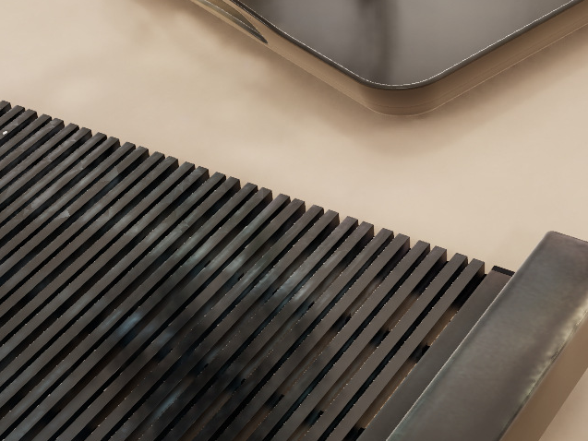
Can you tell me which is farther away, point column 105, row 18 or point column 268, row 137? Point column 105, row 18
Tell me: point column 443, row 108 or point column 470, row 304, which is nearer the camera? Point column 470, row 304
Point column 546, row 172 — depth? 59.7 centimetres
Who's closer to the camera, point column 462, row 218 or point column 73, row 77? Point column 462, row 218
